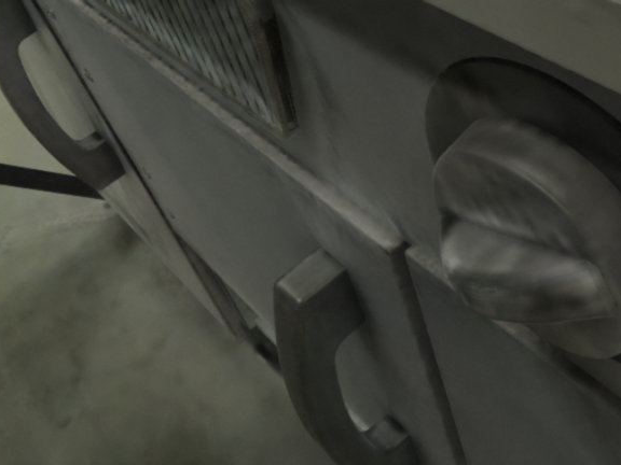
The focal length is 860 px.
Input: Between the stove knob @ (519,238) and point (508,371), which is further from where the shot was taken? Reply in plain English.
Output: Farther: point (508,371)
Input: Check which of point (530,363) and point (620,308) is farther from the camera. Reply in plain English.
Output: Point (530,363), it's more distant.
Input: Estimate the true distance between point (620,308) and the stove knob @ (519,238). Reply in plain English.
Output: approx 1.7cm
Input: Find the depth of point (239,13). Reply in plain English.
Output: It's 17.3cm away.
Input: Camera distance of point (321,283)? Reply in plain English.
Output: Approximately 22.7cm.
